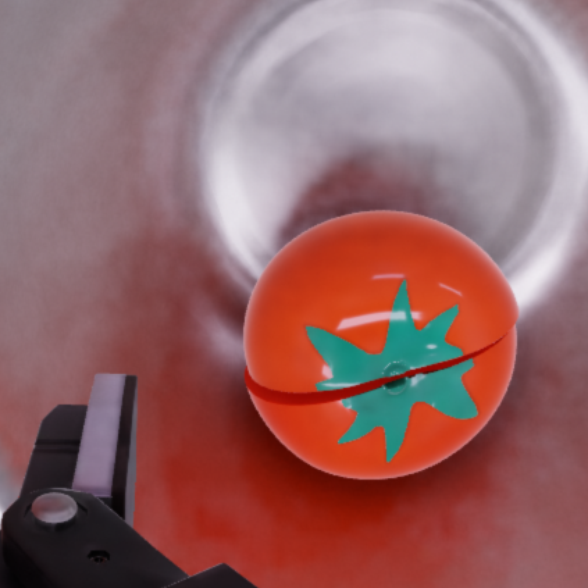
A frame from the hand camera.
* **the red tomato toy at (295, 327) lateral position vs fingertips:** left: 1.0 cm
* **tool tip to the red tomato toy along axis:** 3.7 cm
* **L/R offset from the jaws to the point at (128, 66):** left: 4.5 cm
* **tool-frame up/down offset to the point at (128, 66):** up: 4.8 cm
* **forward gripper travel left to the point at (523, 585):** 2.7 cm
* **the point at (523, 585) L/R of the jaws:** right
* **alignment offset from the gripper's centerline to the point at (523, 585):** right: 3.9 cm; down: 5.5 cm
